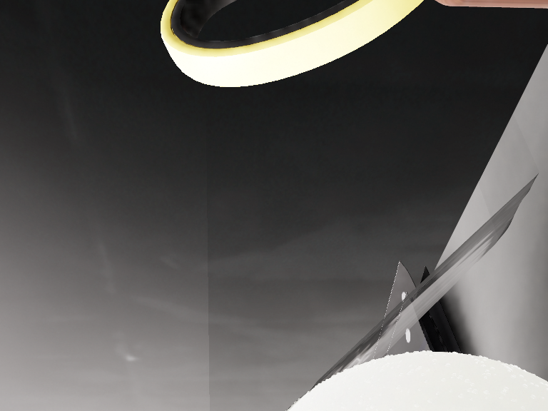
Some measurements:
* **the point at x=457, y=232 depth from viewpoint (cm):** 42.1
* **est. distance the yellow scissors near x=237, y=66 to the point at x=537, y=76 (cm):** 23.2
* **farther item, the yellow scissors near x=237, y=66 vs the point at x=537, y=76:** point at x=537, y=76
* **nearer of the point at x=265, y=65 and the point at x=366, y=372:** point at x=265, y=65
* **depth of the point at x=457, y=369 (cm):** 21.1
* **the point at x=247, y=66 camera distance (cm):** 13.4
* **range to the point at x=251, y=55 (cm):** 13.2
